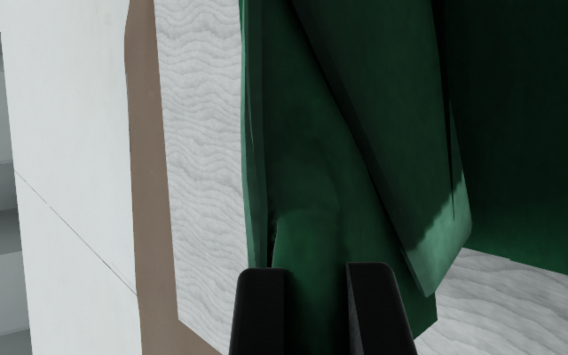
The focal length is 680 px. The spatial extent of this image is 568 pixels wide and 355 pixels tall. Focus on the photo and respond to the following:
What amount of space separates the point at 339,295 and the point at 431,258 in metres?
0.063

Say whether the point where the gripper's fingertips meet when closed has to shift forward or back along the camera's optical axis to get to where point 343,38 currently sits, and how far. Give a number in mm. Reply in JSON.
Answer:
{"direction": "forward", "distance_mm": 27}

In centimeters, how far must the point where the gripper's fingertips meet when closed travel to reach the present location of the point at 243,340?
2.3

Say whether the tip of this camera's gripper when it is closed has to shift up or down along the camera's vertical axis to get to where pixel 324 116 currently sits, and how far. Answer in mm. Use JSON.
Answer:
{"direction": "up", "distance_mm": 32}

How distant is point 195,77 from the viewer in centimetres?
37.1

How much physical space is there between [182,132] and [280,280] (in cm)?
31.7

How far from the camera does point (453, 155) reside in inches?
6.24

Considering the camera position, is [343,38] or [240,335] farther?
[343,38]

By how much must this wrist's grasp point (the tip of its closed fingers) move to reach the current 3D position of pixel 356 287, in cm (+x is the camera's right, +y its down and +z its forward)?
(0.5, -0.7, -1.3)

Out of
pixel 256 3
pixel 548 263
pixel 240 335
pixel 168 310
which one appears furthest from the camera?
pixel 168 310

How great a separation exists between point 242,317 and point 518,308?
141 mm

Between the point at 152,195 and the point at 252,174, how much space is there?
2.038ft

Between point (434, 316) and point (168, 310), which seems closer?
point (434, 316)

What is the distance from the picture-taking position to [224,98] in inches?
13.59

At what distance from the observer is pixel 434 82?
0.501 ft

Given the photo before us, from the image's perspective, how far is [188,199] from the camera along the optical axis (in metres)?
0.403

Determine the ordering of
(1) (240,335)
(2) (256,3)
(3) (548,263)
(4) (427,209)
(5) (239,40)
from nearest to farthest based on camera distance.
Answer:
(1) (240,335) → (2) (256,3) → (4) (427,209) → (3) (548,263) → (5) (239,40)

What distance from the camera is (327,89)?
126mm

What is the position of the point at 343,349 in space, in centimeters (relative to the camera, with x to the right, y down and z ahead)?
(0.8, 2.2, 8.8)

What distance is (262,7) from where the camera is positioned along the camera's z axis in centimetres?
11.4

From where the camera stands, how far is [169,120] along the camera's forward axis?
41.3 cm

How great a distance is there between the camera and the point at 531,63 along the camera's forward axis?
174mm

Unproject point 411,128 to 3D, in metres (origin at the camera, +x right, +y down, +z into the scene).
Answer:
(0.027, -0.010, 0.144)

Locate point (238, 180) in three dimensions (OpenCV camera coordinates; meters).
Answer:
(-0.023, 0.002, 0.344)

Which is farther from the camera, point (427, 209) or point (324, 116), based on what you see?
point (427, 209)

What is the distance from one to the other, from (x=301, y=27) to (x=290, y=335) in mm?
57

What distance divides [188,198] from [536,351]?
247mm
